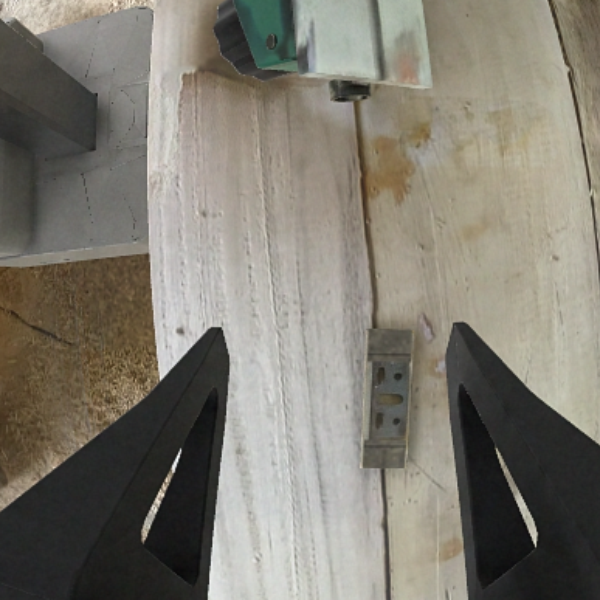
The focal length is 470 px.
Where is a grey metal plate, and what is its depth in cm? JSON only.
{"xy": [382, 424], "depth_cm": 25.4}
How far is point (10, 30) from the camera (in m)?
0.520
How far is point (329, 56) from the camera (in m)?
0.164
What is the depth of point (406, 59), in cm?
19.4
